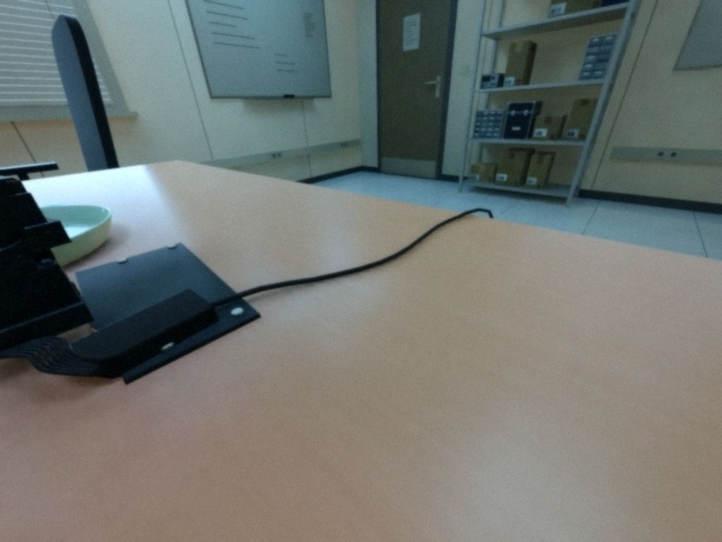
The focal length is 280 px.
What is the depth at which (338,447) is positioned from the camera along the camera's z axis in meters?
0.099

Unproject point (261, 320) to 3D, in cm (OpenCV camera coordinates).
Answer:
(-5.6, 2.8, 16.2)

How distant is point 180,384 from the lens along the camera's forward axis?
0.412 ft

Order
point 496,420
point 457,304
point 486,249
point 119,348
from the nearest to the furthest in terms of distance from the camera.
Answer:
point 496,420 → point 119,348 → point 457,304 → point 486,249

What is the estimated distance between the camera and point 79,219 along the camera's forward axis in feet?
1.027

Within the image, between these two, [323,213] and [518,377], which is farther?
[323,213]

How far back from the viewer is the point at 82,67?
826mm

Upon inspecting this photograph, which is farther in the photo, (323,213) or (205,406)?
(323,213)

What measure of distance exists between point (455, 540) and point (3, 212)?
0.207 metres

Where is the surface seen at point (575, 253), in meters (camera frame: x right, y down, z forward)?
(0.163, -0.013, 0.216)

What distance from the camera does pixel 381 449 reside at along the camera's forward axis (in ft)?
0.321

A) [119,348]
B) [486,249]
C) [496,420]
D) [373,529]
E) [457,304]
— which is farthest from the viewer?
[486,249]

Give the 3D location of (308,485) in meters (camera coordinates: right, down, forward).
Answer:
(-0.016, 0.067, 0.089)

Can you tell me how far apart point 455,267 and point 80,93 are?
1337 mm

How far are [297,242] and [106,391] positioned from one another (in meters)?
0.164

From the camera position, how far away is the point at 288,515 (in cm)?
8.3

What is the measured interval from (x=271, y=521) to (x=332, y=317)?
0.092 meters

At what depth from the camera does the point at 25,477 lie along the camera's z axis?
9.5cm

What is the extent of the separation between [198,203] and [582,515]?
0.448 meters

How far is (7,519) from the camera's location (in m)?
0.085

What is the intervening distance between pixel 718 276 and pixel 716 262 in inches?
1.04

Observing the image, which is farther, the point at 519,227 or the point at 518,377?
the point at 519,227

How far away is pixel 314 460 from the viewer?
96 mm
